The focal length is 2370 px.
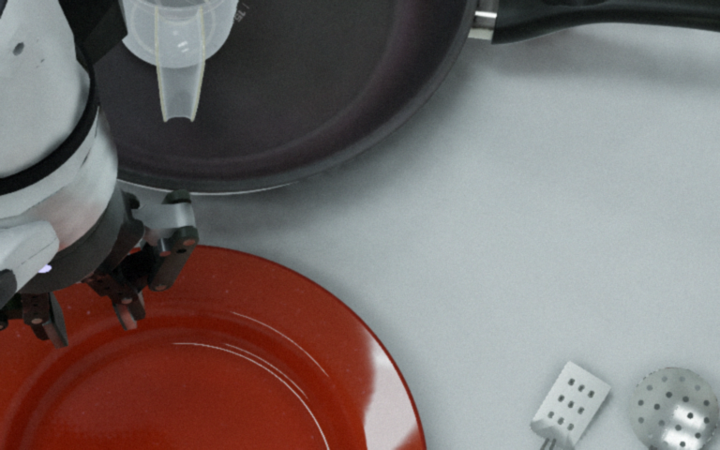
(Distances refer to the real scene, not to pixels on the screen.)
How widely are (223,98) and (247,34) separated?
0.147 ft

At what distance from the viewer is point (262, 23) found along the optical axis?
1376mm

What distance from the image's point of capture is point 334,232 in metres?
1.331

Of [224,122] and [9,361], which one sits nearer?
[9,361]

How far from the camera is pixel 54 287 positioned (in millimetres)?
1048

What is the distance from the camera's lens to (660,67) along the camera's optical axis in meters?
1.395

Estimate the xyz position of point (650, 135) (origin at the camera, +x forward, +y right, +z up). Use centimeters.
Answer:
(137.6, 16.9, 5.2)

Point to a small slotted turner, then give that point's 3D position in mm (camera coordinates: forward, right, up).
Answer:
(572,416), at (1292, 116, -105)

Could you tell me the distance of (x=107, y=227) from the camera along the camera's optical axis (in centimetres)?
104.1

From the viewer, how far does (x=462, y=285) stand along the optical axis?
1324mm

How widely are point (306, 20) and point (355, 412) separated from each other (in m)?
0.253

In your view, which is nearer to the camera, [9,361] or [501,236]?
[9,361]

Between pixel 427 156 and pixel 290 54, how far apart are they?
3.91 inches

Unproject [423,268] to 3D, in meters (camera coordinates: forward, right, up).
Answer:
(1.326, 0.035, -0.024)

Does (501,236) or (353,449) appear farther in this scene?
(501,236)

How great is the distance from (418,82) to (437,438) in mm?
203

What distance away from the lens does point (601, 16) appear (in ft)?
4.346

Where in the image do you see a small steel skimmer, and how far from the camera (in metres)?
[670, 413], 1.296 metres

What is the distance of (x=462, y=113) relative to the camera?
1.370 meters
